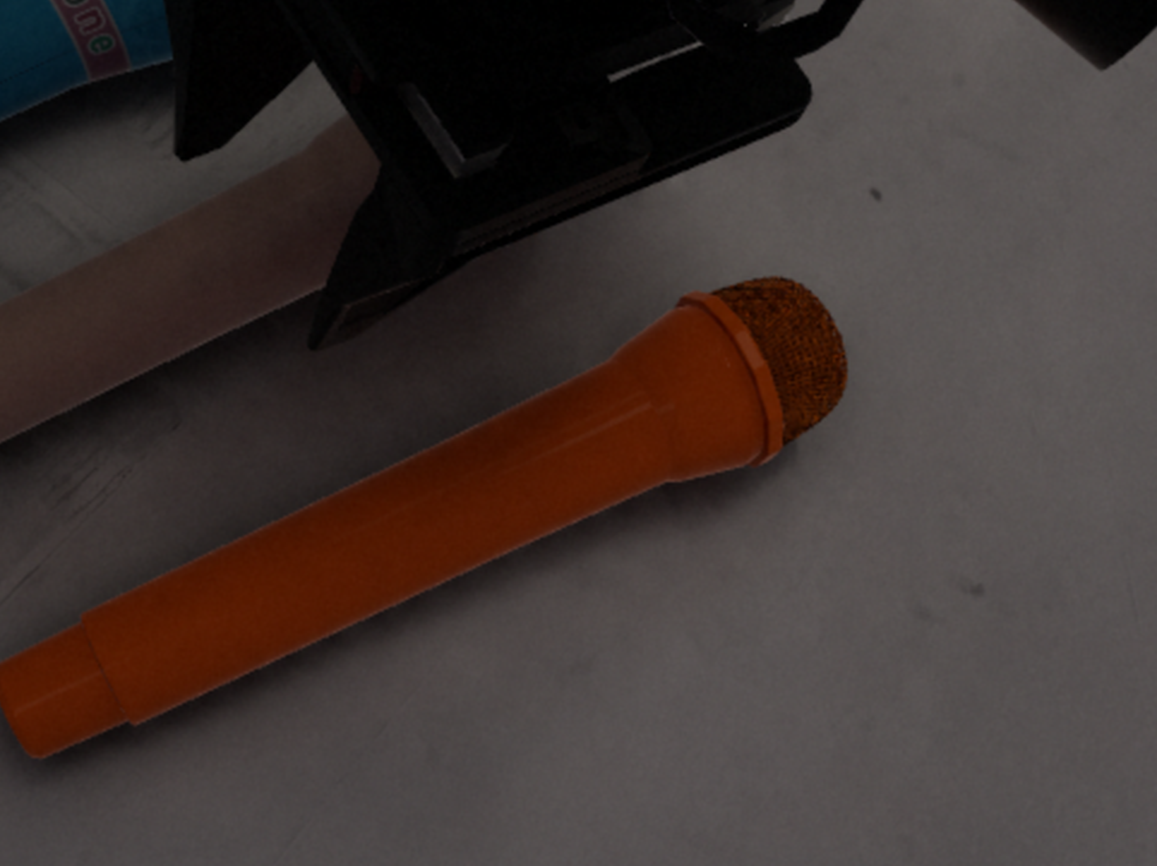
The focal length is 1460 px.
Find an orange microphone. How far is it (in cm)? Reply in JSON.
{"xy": [709, 409], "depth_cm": 38.4}
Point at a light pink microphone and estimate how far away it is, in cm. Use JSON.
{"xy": [190, 272], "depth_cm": 37.0}
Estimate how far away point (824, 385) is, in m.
0.40
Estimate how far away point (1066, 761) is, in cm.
42.9
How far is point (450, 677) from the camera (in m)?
0.39
